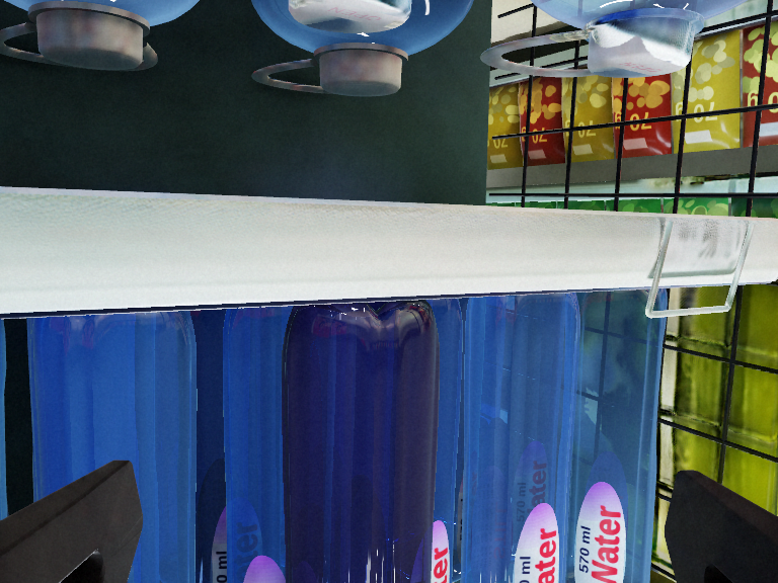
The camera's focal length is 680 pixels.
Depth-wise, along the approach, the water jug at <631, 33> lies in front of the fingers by 24.9 centimeters.
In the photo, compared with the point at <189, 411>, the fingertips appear lower.
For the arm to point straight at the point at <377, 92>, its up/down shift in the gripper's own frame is 1.2 centimeters up.
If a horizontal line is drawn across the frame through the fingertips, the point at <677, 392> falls above it.
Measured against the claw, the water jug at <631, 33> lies right.
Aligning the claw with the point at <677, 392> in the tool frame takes 18.1 centimeters to the right and 17.4 centimeters down.
